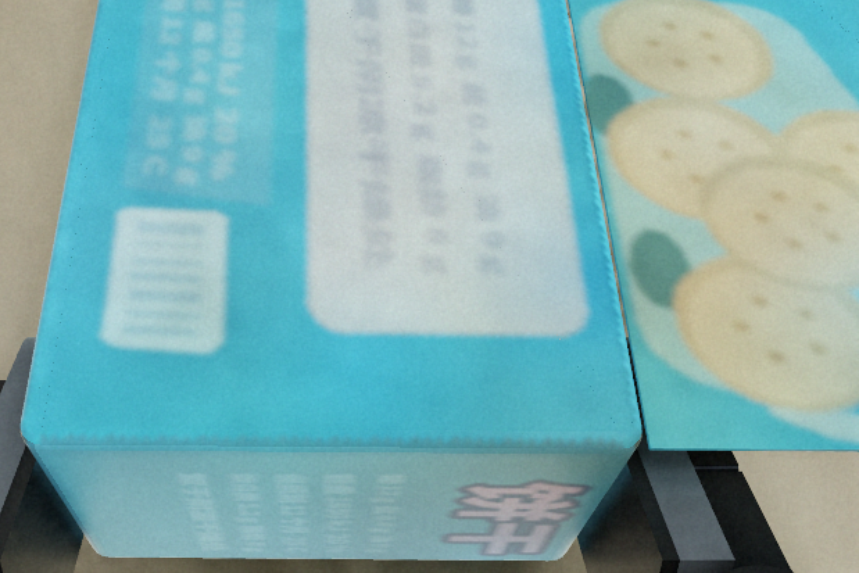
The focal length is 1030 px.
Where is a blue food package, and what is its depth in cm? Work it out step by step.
Pixel: (300, 140)
Edge pixels: (55, 233), (606, 233)
Apparent span = 606 - 55 = 551 px
Real span ≈ 5.9 cm
Distance from the camera = focal length * real span / apparent span = 1030 * 5.9 / 551 = 11.0 cm
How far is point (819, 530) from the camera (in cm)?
15.7
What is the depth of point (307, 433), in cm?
9.7
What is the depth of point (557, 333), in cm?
10.3
